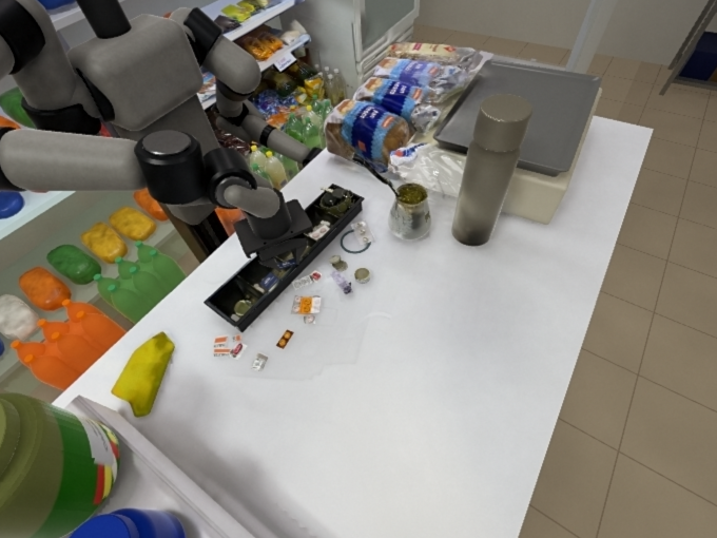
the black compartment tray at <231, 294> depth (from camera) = 626 mm.
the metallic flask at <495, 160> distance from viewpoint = 517 mm.
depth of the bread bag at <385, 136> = 728 mm.
